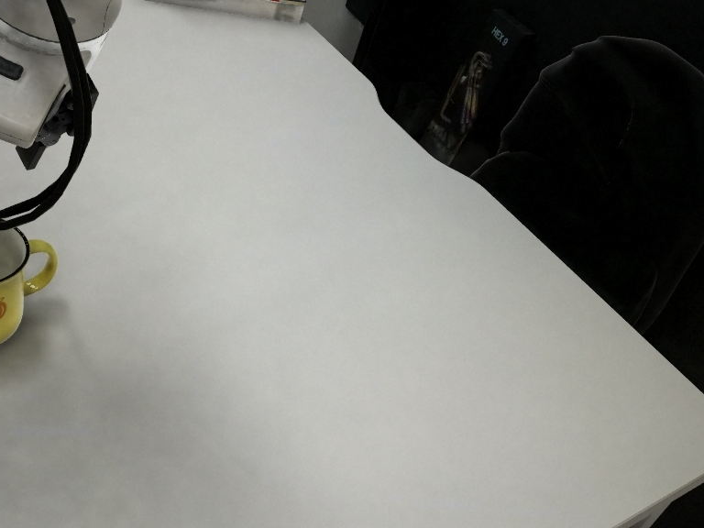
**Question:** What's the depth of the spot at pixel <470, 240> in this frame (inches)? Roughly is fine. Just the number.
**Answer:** 43

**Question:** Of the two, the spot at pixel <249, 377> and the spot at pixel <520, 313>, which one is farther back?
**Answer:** spot at pixel <520, 313>

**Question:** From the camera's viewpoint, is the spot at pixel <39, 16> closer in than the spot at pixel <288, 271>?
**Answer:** yes

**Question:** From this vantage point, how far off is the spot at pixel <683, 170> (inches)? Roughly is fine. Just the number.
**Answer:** 44

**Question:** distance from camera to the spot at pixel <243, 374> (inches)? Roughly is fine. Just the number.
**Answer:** 33

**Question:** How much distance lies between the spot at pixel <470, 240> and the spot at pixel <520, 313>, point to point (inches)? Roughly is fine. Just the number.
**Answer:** 5

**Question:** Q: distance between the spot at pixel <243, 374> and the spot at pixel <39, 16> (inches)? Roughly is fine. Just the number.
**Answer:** 17

